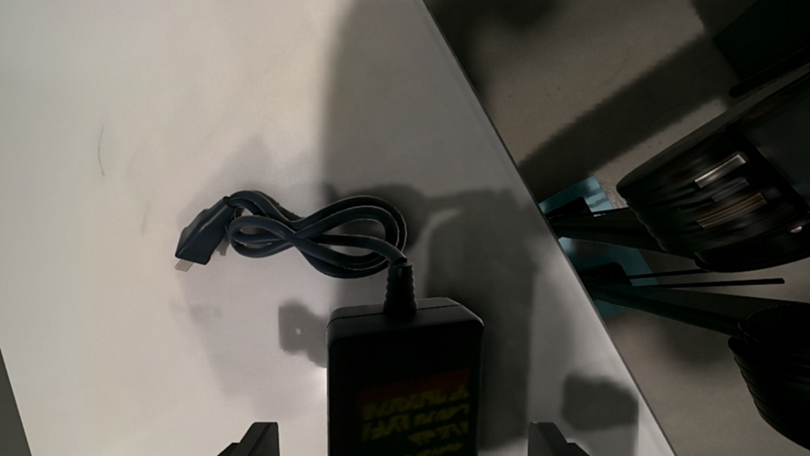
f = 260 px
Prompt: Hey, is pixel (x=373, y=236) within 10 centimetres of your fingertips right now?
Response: yes

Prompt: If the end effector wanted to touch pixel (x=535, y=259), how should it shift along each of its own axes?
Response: 4.8 centimetres right, 6.2 centimetres up, 0.6 centimetres forward

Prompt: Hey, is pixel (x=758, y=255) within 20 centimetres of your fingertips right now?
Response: no

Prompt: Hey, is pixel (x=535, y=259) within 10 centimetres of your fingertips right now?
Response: yes

